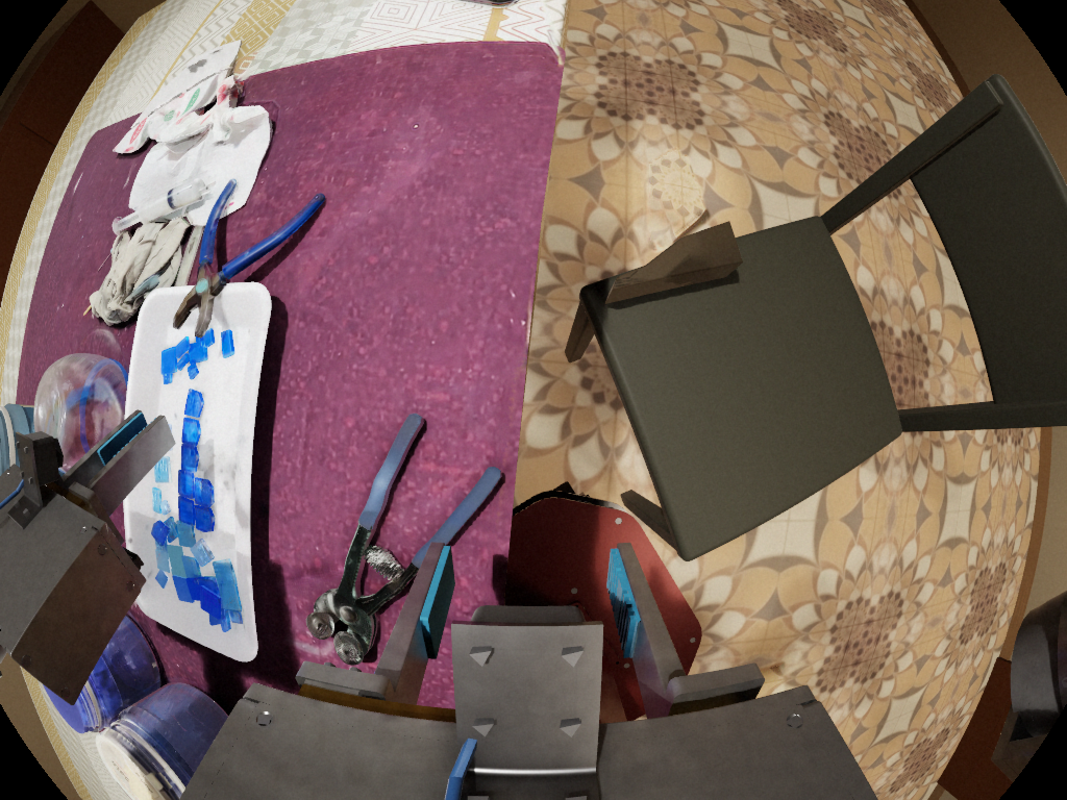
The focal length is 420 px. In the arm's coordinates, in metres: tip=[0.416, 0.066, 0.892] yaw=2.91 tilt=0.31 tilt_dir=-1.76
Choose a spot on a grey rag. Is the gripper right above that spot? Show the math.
Grey rag: at (159, 254)
Going straight down, the gripper lands at: (538, 454)
Gap right in the picture ≈ -0.330 m
Gap up in the picture ≈ 0.205 m
Picture right, in the arm's axes = (cos(yaw), sin(yaw)) = (cos(2.91), sin(2.91)) = (-0.973, 0.230)
Picture up, in the arm's axes = (-sin(yaw), cos(yaw)) = (-0.230, -0.973)
Move = gap right · picture right + gap up · picture up = -0.330 · (-0.973, 0.230) + 0.205 · (-0.230, -0.973) = (0.274, -0.275) m
Target = tip + move = (0.416, 0.066) + (0.274, -0.275) = (0.690, -0.209) m
Distance to move = √(0.274² + (-0.275)²) = 0.388 m
Lined up (within 0.02 m)? 0.388 ≥ 0.02, so no
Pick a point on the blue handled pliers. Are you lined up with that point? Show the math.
Blue handled pliers: at (204, 289)
Going straight down, the gripper lands at: (538, 454)
Gap right in the picture ≈ -0.235 m
Gap up in the picture ≈ 0.154 m
Picture right, in the arm's axes = (cos(yaw), sin(yaw)) = (cos(2.91), sin(2.91)) = (-0.973, 0.230)
Picture up, in the arm's axes = (-sin(yaw), cos(yaw)) = (-0.230, -0.973)
Move = gap right · picture right + gap up · picture up = -0.235 · (-0.973, 0.230) + 0.154 · (-0.230, -0.973) = (0.193, -0.204) m
Target = tip + move = (0.416, 0.066) + (0.193, -0.204) = (0.609, -0.138) m
Distance to move = √(0.193² + (-0.204)²) = 0.281 m
Lined up (within 0.02 m)? 0.281 ≥ 0.02, so no
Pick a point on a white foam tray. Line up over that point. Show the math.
White foam tray: at (237, 385)
Going straight down, the gripper lands at: (538, 454)
Gap right in the picture ≈ -0.213 m
Gap up in the picture ≈ 0.087 m
Picture right, in the arm's axes = (cos(yaw), sin(yaw)) = (cos(2.91), sin(2.91)) = (-0.973, 0.230)
Picture up, in the arm's axes = (-sin(yaw), cos(yaw)) = (-0.230, -0.973)
Move = gap right · picture right + gap up · picture up = -0.213 · (-0.973, 0.230) + 0.087 · (-0.230, -0.973) = (0.187, -0.134) m
Target = tip + move = (0.416, 0.066) + (0.187, -0.134) = (0.603, -0.068) m
Distance to move = √(0.187² + (-0.134)²) = 0.230 m
Lined up to begin with (within 0.02 m)? 0.230 ≥ 0.02, so no
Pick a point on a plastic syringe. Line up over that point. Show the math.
Plastic syringe: at (160, 208)
Going straight down, the gripper lands at: (538, 454)
Gap right in the picture ≈ -0.336 m
Gap up in the picture ≈ 0.249 m
Picture right, in the arm's axes = (cos(yaw), sin(yaw)) = (cos(2.91), sin(2.91)) = (-0.973, 0.230)
Picture up, in the arm's axes = (-sin(yaw), cos(yaw)) = (-0.230, -0.973)
Move = gap right · picture right + gap up · picture up = -0.336 · (-0.973, 0.230) + 0.249 · (-0.230, -0.973) = (0.270, -0.320) m
Target = tip + move = (0.416, 0.066) + (0.270, -0.320) = (0.686, -0.254) m
Distance to move = √(0.270² + (-0.320)²) = 0.419 m
Lined up to begin with (within 0.02 m)? 0.419 ≥ 0.02, so no
